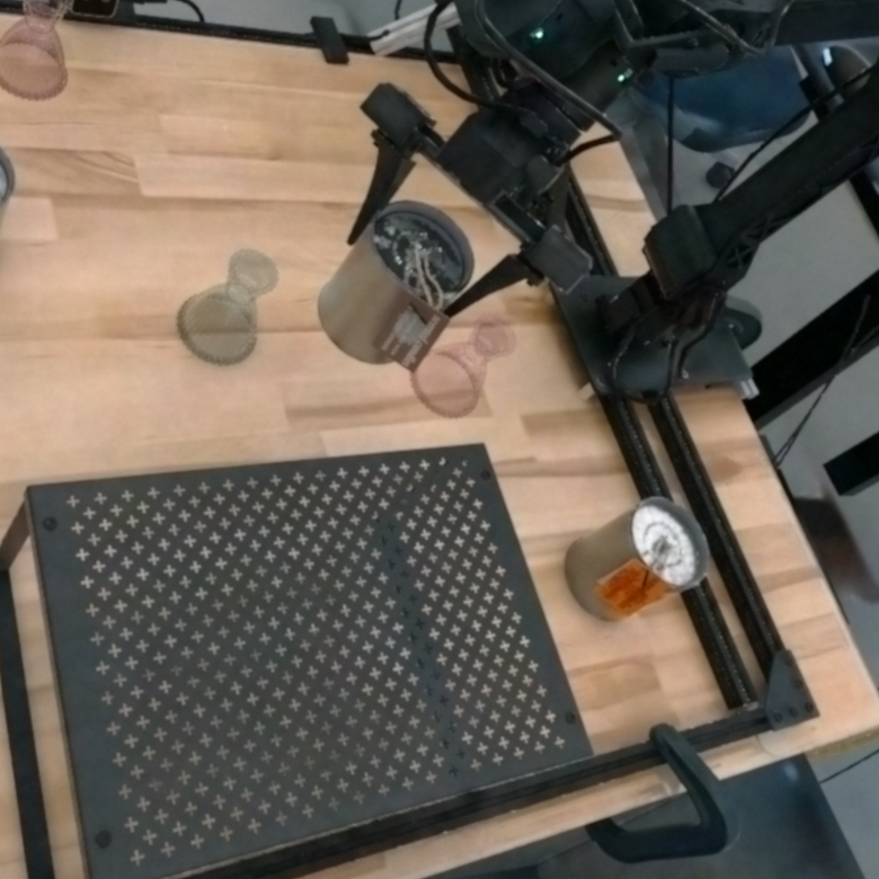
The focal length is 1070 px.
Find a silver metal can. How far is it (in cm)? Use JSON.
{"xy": [339, 305], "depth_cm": 73.0}
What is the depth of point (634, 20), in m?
0.619
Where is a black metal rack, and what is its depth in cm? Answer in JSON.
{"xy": [74, 674], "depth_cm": 56.5}
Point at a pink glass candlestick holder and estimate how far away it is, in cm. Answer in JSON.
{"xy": [43, 68], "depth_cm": 89.8}
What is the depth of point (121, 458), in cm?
79.0
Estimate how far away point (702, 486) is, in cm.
100.0
